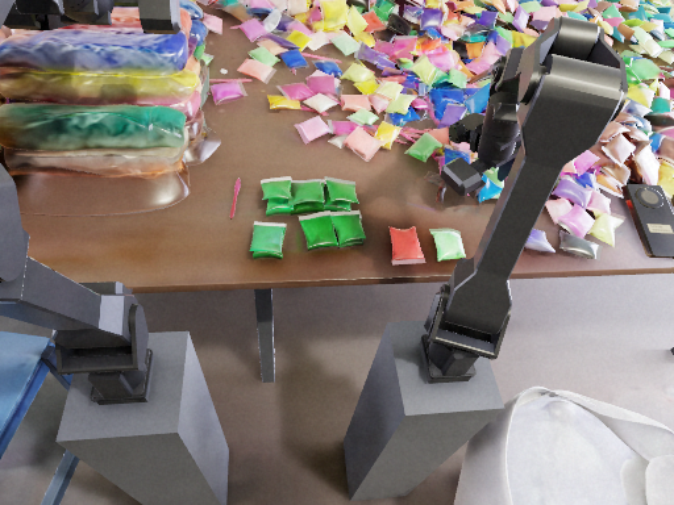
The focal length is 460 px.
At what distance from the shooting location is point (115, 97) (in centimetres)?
74.9

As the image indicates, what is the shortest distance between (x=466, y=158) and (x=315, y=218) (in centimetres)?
32.9

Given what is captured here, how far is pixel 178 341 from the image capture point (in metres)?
0.64

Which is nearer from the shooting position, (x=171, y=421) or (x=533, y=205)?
(x=533, y=205)

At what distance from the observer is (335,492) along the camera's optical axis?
110.6cm

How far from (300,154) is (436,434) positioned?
0.56 metres

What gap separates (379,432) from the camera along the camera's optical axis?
29.74 inches

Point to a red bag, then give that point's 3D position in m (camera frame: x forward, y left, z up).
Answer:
[407, 242], at (0.761, -0.118, 0.017)

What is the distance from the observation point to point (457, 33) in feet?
3.82

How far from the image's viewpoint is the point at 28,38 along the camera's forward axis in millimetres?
703

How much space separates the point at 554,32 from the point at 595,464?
730 millimetres

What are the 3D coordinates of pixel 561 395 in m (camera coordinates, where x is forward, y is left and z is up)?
(0.831, -0.410, -0.261)

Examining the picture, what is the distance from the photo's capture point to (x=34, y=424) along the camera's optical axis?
113.3 cm

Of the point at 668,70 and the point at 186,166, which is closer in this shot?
the point at 186,166

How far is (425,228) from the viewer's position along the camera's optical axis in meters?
0.81

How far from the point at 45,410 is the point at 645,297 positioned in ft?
6.21

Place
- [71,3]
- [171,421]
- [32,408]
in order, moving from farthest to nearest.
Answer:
[32,408] → [171,421] → [71,3]

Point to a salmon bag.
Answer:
(370, 144)

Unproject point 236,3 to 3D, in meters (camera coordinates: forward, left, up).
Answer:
(1.200, 0.266, 0.658)
